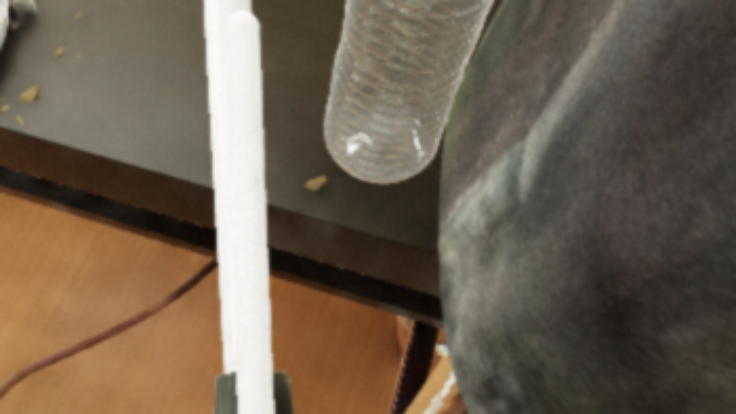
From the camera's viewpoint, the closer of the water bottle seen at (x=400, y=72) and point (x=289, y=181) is the water bottle seen at (x=400, y=72).
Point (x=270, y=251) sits 708mm from the camera.
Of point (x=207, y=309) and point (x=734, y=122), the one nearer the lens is point (x=734, y=122).
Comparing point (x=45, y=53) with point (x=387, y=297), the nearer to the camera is point (x=45, y=53).
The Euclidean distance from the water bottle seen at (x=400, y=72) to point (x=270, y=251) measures 346mm.
